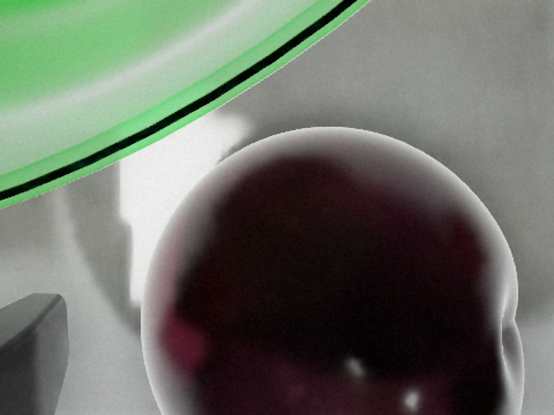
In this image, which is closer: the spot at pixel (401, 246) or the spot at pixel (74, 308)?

spot at pixel (401, 246)

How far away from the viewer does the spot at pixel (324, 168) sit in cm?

9.5

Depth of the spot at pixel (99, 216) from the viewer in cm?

13.5

